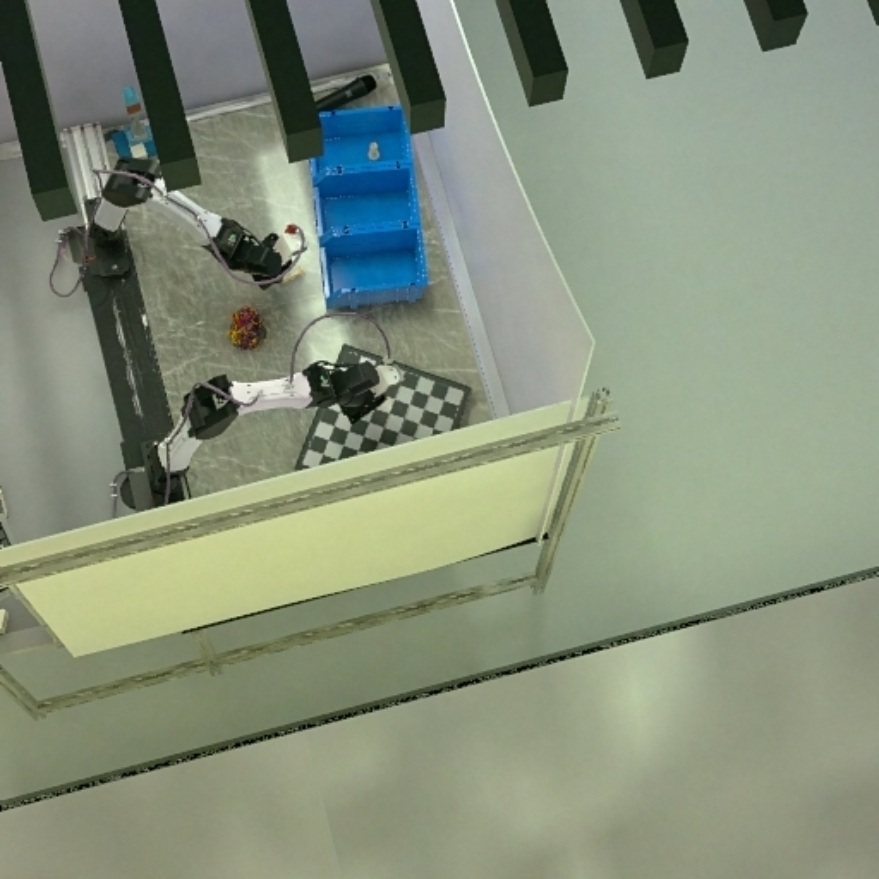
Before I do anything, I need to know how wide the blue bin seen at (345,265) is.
~0.17 m
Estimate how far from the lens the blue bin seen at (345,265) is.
~4.44 m
